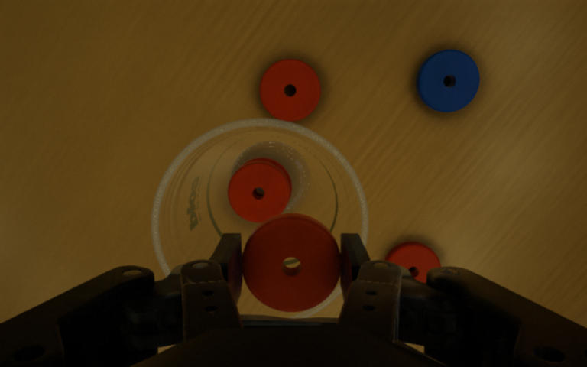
| hand lateral shift for the blue disc at pixel 446,60 | right 9.4 centimetres |
| distance camera to the blue disc at pixel 446,60 | 29.9 centimetres |
| tool-frame planar end effector move to the red-orange disc at pixel 280,70 | left 0.7 centimetres, up 7.6 centimetres |
| fingertips to the red-orange disc at pixel 280,70 along approach axis | 12.2 centimetres |
